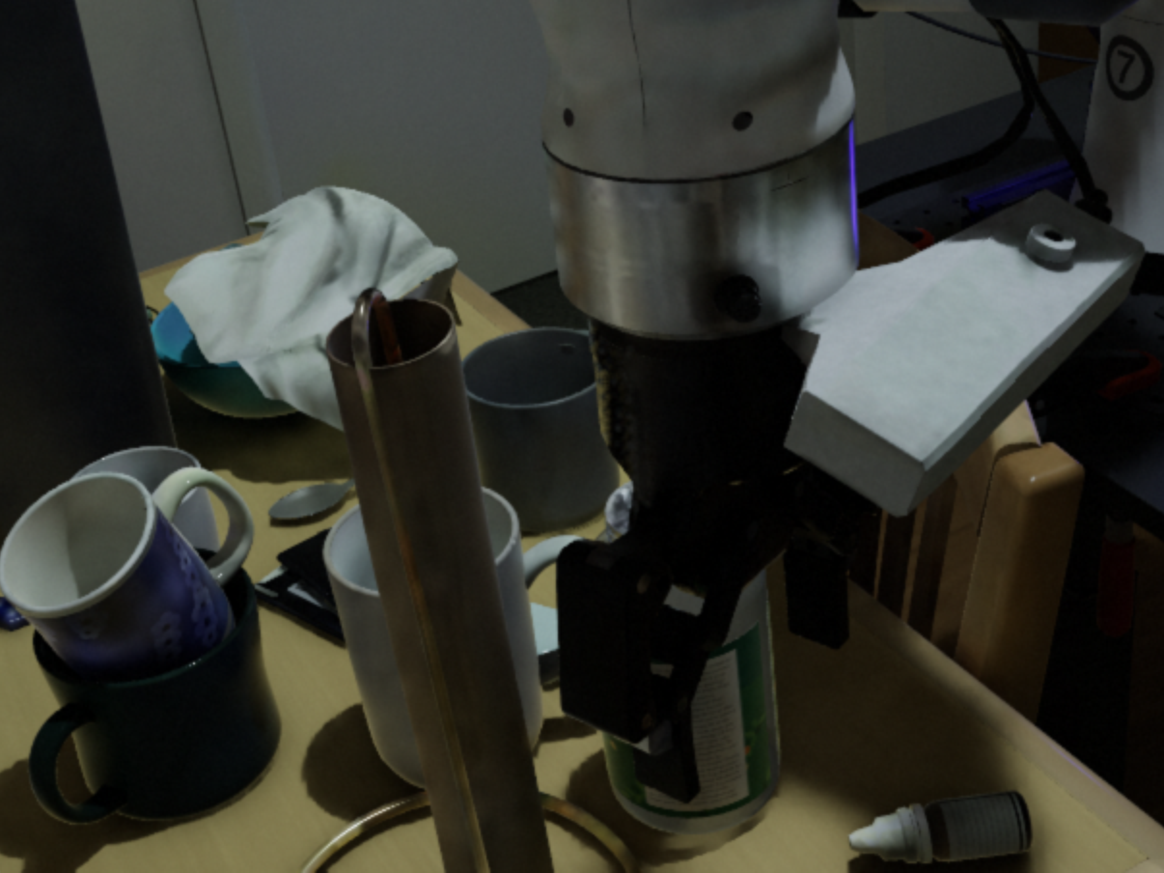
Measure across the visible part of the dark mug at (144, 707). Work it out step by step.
Real span ≈ 11.4 cm
Edges: (40, 729), (270, 681)
Apparent span = √((270 - 40)² + (729 - 681)²) = 235 px
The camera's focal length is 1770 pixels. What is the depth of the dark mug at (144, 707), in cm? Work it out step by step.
Distance = focal length × real span / apparent span = 1770 × 11.4 / 235 = 85.9 cm
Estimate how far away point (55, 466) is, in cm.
102.9
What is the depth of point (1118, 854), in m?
0.749
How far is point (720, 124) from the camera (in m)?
0.456
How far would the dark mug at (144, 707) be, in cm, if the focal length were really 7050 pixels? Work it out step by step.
Distance = focal length × real span / apparent span = 7050 × 11.4 / 235 = 342.0 cm
